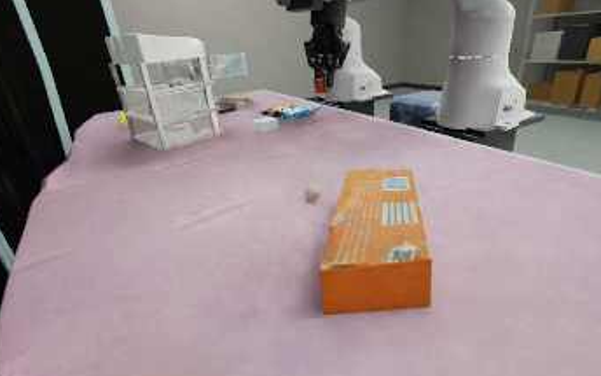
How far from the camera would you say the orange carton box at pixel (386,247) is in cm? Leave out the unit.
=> 28.1
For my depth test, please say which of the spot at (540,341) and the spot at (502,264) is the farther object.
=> spot at (502,264)
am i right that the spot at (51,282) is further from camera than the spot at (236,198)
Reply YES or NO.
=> NO
